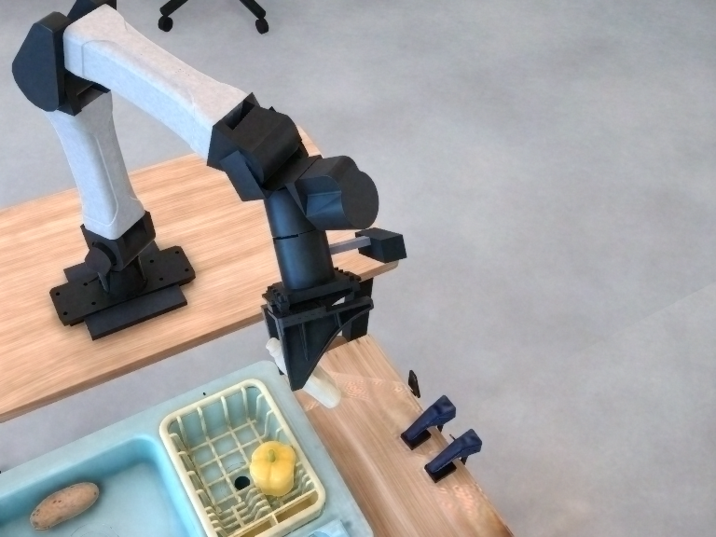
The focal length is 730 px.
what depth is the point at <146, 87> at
Close to 71.4cm.
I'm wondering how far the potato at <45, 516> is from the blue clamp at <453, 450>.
I get 46.7cm.
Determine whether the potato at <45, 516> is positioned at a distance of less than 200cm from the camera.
yes
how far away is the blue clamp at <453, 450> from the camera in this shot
88.8cm, roughly.
